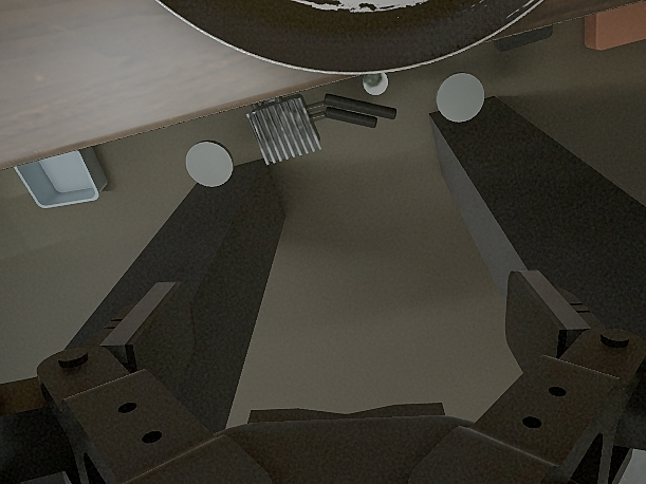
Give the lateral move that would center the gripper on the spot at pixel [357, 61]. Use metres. Right by 0.004 m.
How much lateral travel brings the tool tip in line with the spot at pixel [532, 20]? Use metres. Right by 0.087 m.
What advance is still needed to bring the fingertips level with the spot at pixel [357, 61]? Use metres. 0.123 m.
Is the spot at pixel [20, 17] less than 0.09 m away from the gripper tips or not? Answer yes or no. No.
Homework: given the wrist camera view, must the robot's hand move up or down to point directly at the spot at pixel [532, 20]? Up.
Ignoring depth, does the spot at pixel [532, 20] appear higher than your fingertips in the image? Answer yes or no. Yes.
